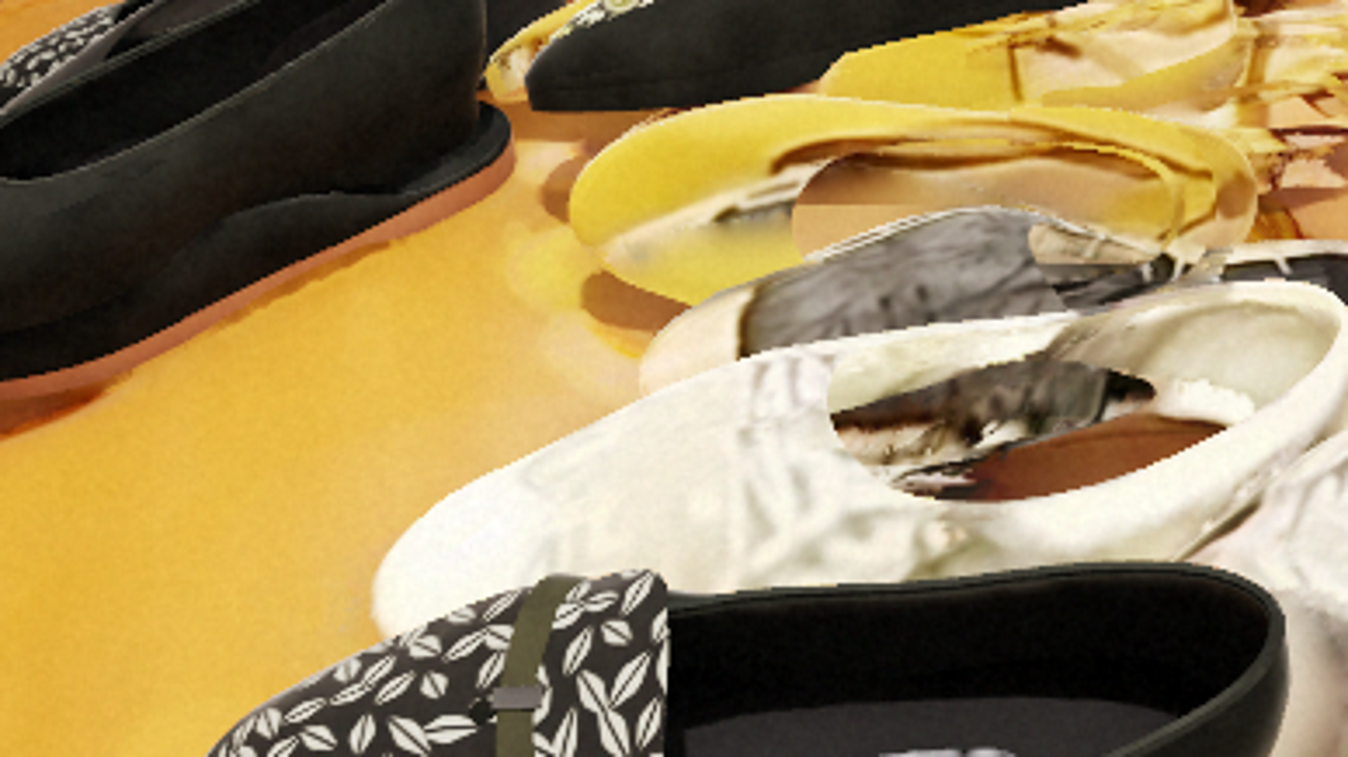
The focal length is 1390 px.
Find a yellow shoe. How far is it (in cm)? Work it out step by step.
Pixel: (713, 189)
Edges: (570, 204), (1257, 185)
Size in the image = sqrt((1257 - 570)^2 + (204 - 185)^2) = 687 px
Real size ≈ 22.0 cm
Distance from the camera = focal length * real size / size in the image = 1390 * 22.0 / 687 = 44.5 cm
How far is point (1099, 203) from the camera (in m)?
0.43
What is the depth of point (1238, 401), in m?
0.37
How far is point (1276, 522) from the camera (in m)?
0.30
